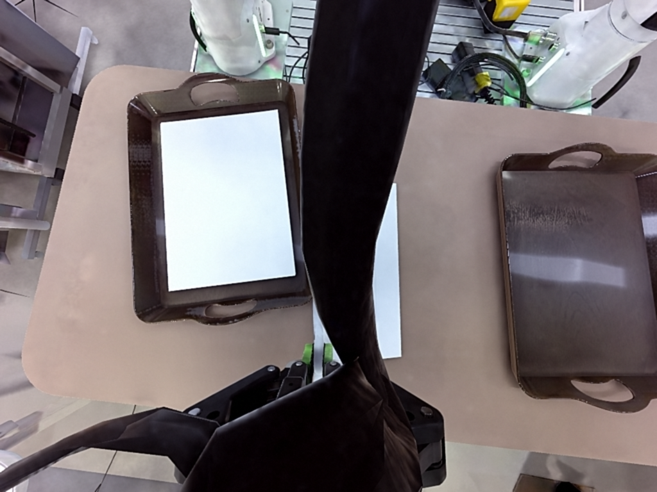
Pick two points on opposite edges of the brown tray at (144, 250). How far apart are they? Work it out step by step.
Physical size ≈ 41.9 cm
Edges: (212, 72), (223, 325)
Apparent size = √((223 − 212)² + (325 − 72)²) = 253 px
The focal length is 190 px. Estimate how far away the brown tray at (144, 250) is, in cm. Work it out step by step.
Distance from the camera = focal length × physical size / apparent size = 190 × 41.9 / 253 = 31.5 cm
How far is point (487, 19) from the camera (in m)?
0.52
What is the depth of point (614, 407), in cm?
28.5
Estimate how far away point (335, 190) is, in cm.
4.0
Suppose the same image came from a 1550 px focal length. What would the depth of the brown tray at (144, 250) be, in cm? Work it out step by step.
Distance from the camera = focal length × physical size / apparent size = 1550 × 41.9 / 253 = 256.7 cm
